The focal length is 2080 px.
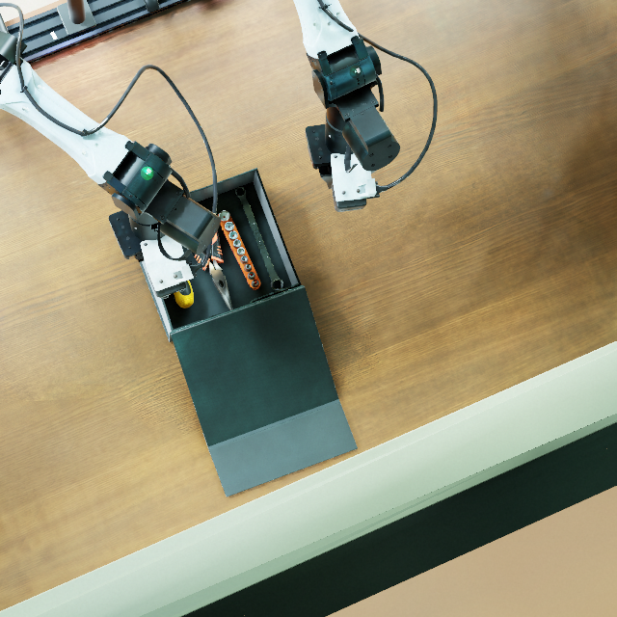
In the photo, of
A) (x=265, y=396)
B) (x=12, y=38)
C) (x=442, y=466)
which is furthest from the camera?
(x=265, y=396)

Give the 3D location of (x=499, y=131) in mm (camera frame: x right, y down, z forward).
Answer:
(284, -263, 3095)

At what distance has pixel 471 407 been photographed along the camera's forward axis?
1678 mm

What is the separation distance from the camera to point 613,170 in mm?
3101

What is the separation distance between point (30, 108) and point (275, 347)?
570mm

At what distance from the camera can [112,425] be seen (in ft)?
9.758

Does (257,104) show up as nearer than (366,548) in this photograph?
No

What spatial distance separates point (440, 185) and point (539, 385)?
1409 mm

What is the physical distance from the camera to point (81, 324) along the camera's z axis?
2994mm

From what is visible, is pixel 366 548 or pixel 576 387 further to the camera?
pixel 366 548

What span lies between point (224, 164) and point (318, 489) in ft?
4.739

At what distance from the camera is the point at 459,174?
3.079 m

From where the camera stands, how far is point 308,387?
2.991 m

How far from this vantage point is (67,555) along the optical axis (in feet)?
9.643

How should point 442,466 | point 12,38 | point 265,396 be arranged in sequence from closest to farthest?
1. point 442,466
2. point 12,38
3. point 265,396

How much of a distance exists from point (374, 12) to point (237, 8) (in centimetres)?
20.5

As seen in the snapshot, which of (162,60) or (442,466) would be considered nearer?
(442,466)

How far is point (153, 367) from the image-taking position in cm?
299.3

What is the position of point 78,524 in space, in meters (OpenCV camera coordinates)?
(-0.326, 0.306, 2.948)

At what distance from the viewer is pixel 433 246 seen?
305.8 cm

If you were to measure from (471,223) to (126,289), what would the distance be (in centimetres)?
51.7

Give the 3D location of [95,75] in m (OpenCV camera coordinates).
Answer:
(-0.312, -0.342, 3.055)

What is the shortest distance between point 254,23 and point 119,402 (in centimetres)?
59.9
